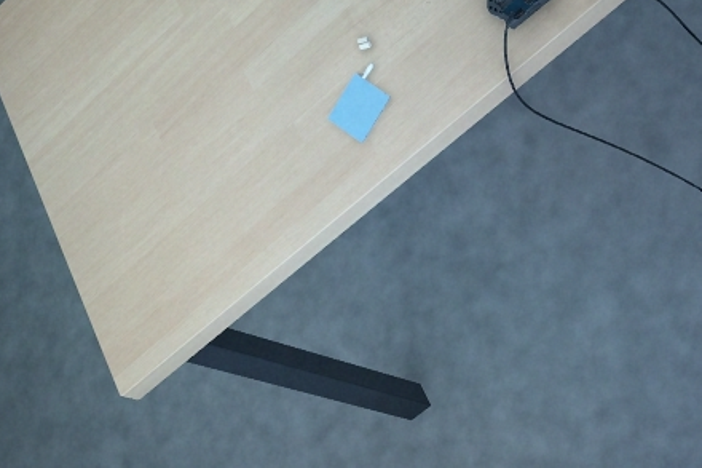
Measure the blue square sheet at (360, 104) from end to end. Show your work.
Physical span: about 7.6 cm
Edge pixels: (344, 130), (373, 84)
Span in pixels = sqrt((373 - 344)^2 + (130 - 84)^2) = 54 px
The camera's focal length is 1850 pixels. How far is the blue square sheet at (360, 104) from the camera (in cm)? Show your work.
Depth = focal length * physical span / span in pixels = 1850 * 7.6 / 54 = 260.4 cm
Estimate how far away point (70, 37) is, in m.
3.000
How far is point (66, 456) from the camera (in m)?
3.823
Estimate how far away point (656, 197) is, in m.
3.145
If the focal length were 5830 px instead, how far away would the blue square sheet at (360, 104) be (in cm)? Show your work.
Depth = focal length * physical span / span in pixels = 5830 * 7.6 / 54 = 820.5 cm
